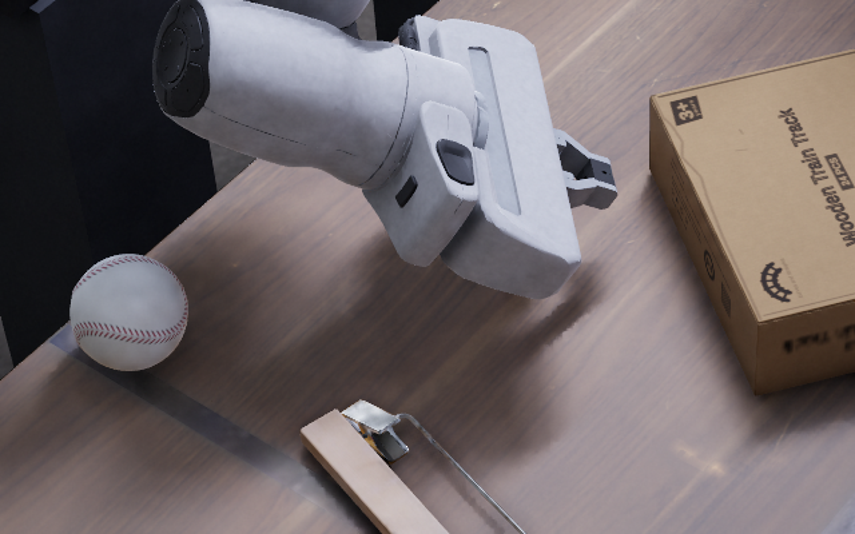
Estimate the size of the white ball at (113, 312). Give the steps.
Actual size ≈ 7.2 cm
Opposite edges: (69, 312), (188, 312)
Size in pixels = 188 - 69 = 119 px
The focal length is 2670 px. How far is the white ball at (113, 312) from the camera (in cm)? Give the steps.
Distance from the camera = focal length × actual size / size in pixels = 2670 × 7.2 / 119 = 161.5 cm
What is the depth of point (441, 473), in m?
1.590
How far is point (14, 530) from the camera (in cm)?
157.9
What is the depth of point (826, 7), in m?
1.850
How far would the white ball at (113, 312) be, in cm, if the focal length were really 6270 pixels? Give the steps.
Distance from the camera = focal length × actual size / size in pixels = 6270 × 7.2 / 119 = 379.4 cm
